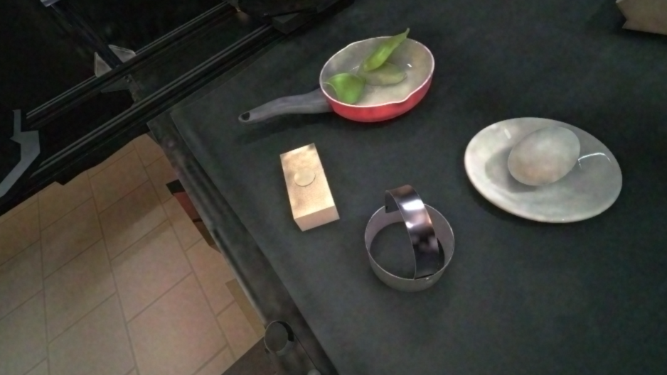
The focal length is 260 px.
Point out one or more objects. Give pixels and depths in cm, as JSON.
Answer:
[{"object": "metal biscuit cutter", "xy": [414, 215], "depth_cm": 13.7}, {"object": "green vegetable", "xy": [347, 95], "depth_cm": 28.1}, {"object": "white egg", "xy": [527, 159], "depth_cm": 18.7}]

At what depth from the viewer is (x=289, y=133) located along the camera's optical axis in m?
0.30

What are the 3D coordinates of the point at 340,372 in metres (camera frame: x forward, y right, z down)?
(0.164, 0.004, 0.118)

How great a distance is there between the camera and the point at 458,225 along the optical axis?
8.03 inches

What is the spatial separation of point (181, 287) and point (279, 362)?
108.3 centimetres

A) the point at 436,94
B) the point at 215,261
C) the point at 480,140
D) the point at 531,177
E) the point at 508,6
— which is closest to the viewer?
the point at 531,177

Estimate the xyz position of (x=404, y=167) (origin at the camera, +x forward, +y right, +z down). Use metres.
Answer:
(0.242, 0.063, -0.018)

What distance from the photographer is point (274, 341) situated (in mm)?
162

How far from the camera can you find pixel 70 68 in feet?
1.42

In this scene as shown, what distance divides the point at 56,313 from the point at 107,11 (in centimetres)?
135.1

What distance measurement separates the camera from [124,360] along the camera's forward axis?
3.023 ft

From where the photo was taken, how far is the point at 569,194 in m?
0.20

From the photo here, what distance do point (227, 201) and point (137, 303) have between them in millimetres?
1143

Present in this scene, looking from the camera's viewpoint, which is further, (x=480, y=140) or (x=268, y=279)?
(x=480, y=140)

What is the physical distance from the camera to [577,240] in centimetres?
18.4

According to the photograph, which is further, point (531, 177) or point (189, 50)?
point (189, 50)

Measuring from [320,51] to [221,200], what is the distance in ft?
0.83

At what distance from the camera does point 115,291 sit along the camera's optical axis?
1084 millimetres
